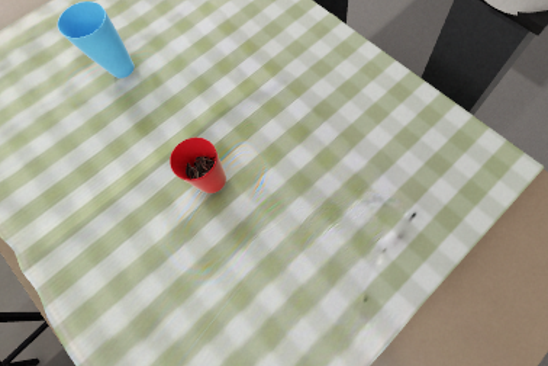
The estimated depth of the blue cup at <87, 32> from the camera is fifty-five centimetres.
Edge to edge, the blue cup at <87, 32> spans seven centimetres.
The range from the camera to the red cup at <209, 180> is forty-six centimetres.
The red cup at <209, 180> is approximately nine centimetres in width.
